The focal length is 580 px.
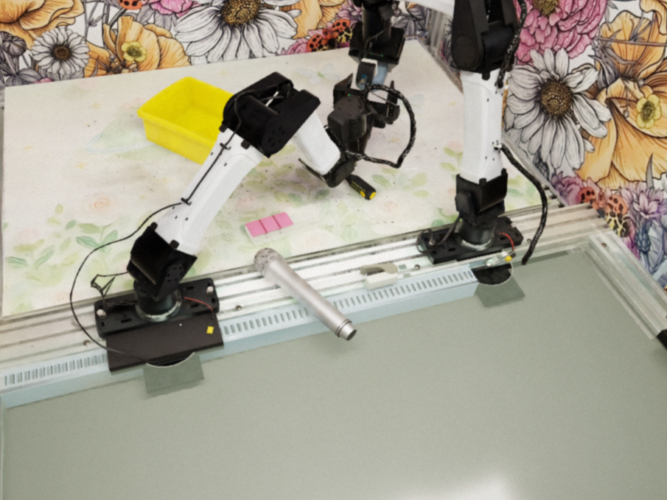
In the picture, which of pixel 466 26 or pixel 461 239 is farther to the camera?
pixel 461 239

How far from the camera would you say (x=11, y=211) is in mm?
1123

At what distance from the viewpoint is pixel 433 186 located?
127.4 cm

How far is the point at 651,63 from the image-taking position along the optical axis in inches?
42.14

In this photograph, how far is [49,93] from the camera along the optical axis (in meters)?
1.388

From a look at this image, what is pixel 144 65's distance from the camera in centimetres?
150.1

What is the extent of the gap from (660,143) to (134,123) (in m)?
1.091

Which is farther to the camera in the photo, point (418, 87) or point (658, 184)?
point (418, 87)

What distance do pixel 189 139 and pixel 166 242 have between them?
41.5 centimetres

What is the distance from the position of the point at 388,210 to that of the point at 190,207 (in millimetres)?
468

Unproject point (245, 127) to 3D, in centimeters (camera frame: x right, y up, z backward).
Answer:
(-13.2, 18.4, -87.7)

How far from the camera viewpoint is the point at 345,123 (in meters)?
1.054

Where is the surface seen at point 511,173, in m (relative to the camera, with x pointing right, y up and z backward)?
(0.403, 0.173, -1.328)

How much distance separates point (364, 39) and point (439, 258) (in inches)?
18.59

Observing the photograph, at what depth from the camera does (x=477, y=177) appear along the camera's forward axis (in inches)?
40.61

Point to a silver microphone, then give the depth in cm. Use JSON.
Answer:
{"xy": [267, 259], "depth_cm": 103.3}

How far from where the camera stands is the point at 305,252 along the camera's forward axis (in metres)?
1.114

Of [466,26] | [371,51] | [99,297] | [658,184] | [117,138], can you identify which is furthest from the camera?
[117,138]
